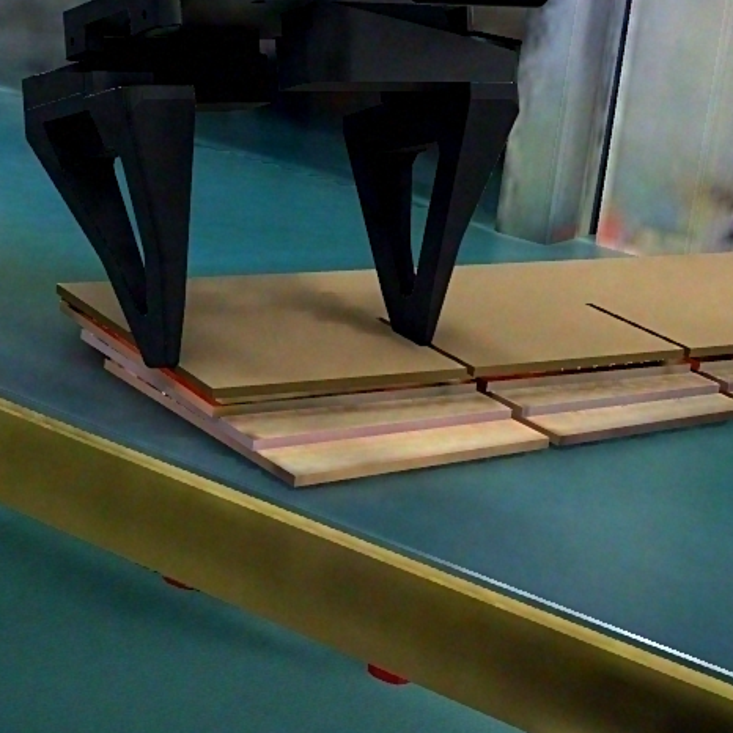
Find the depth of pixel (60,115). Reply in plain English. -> The distance from the camera to pixel (60,115) is 50.6 cm.
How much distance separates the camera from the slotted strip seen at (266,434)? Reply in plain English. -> The distance from the camera to the slotted strip seen at (266,434) comes out to 49.6 cm.
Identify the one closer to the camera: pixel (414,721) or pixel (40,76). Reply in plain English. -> When pixel (414,721) and pixel (40,76) are compared by distance to the camera, the closer is pixel (40,76).
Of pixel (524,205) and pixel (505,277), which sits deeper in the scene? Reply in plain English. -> Looking at pixel (524,205) and pixel (505,277), the one further back is pixel (524,205).
